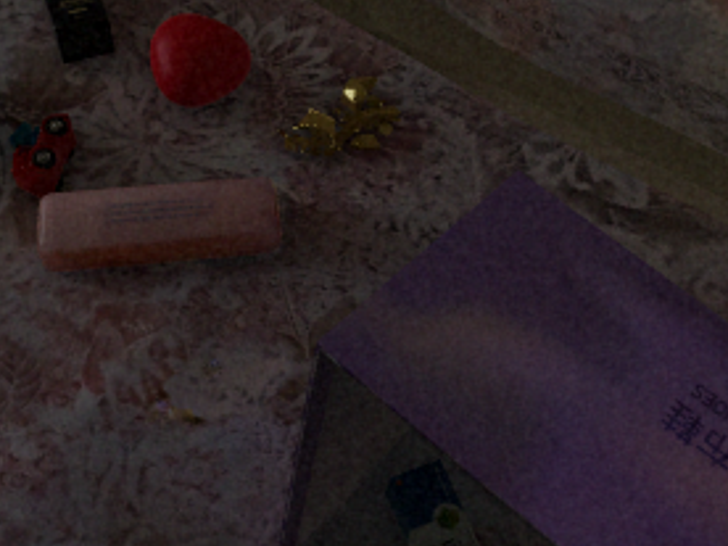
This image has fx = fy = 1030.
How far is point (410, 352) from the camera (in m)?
0.39
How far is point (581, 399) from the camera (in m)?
0.38
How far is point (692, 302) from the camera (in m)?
0.42
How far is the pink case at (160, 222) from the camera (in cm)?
64.0
